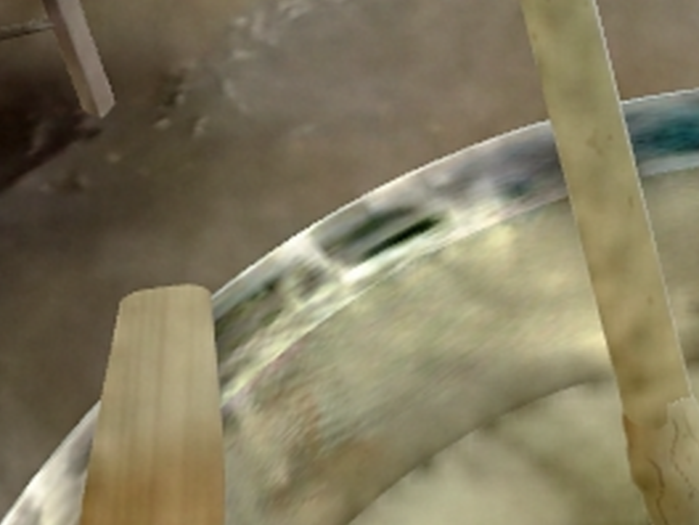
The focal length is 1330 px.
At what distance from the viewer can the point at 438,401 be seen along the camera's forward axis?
1.734 feet

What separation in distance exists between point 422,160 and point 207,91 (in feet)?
0.833

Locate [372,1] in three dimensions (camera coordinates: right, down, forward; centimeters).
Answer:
(2.6, -29.9, 151.8)

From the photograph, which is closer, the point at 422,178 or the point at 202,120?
the point at 422,178

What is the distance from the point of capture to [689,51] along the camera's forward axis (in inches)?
56.52

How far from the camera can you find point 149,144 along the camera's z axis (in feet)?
4.670

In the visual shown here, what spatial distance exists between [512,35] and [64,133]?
495 mm

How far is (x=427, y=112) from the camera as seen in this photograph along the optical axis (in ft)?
4.650

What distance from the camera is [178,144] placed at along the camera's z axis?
55.92 inches

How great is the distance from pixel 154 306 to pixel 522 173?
0.458ft

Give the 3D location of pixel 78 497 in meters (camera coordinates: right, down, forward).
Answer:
(-0.084, 0.073, 0.432)

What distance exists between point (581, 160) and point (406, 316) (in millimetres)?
88

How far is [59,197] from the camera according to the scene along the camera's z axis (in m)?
1.393

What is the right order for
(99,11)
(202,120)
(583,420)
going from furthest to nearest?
1. (99,11)
2. (202,120)
3. (583,420)

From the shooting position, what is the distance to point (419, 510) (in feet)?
1.727

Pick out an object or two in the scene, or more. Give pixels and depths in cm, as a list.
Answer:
- wooden stick [165, 343]: 45.1 cm

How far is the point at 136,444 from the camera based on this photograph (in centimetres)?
42.9

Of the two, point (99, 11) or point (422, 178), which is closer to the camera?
point (422, 178)
